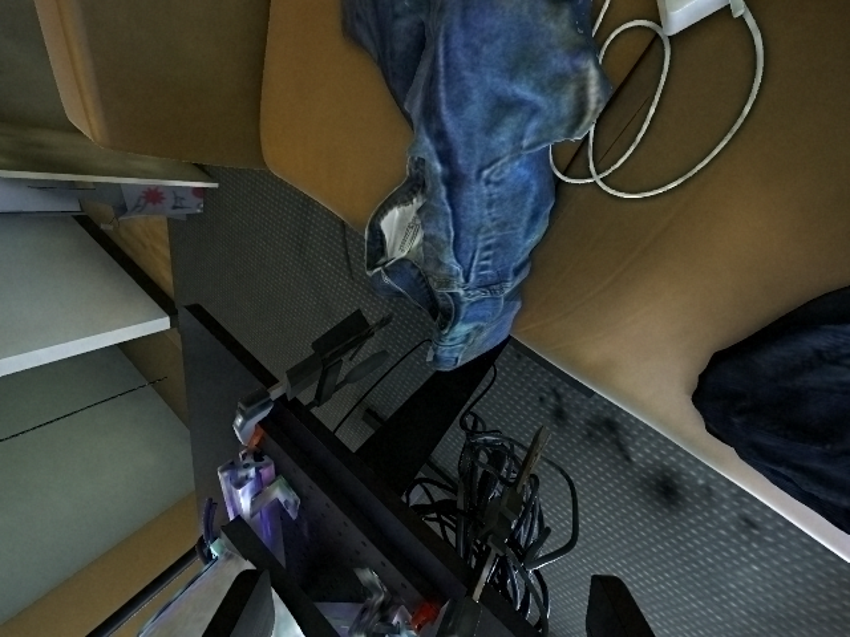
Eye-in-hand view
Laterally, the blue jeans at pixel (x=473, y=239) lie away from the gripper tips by fifty millimetres right.
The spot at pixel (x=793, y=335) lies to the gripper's right.
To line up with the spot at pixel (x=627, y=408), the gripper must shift right.
